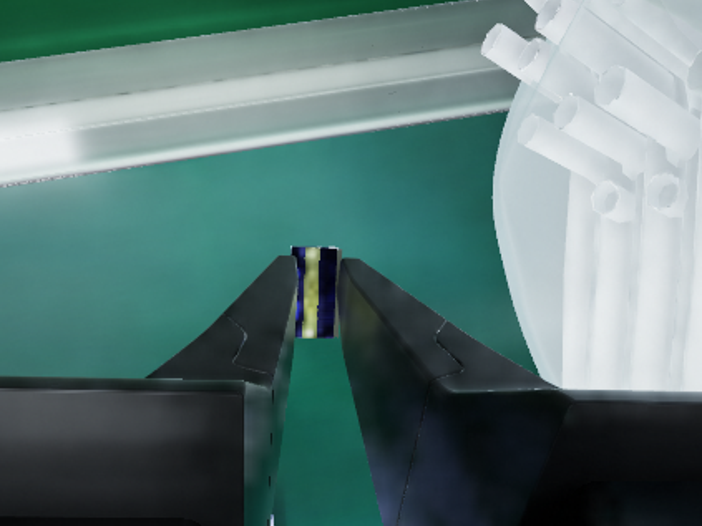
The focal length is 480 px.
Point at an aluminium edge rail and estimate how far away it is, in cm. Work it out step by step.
Location: (204, 78)
Edges: (87, 51), (103, 172)
Size in the image = √((103 − 87)² + (172 − 51)²) = 122 px
Physical size ≈ 4.8 cm
Distance from the camera = focal length × physical size ÷ size in the image = 480 × 4.8 ÷ 122 = 18.9 cm
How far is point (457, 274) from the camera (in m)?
0.194
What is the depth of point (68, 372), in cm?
18.3
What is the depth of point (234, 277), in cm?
18.8
